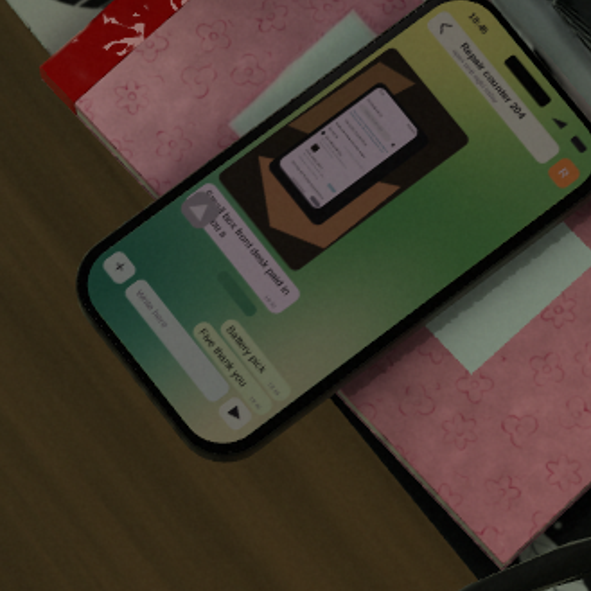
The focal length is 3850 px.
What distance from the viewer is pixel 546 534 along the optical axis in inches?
42.32

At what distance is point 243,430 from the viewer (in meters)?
1.062

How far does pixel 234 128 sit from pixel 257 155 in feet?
0.052

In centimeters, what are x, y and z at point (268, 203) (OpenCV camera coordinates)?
(-0.8, -2.6, 107.9)

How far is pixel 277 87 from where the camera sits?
109.8 cm

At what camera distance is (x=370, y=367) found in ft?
3.532

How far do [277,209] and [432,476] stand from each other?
0.087 meters

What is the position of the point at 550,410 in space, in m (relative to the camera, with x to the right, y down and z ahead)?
(0.071, 0.032, 1.074)

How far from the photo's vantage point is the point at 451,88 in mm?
1088

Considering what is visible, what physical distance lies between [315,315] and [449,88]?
0.250 feet

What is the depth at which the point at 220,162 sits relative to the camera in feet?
3.551

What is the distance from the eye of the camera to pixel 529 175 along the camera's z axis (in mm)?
1082

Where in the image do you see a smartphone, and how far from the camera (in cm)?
(354,220), 107.8 cm

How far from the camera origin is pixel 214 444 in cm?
106.1
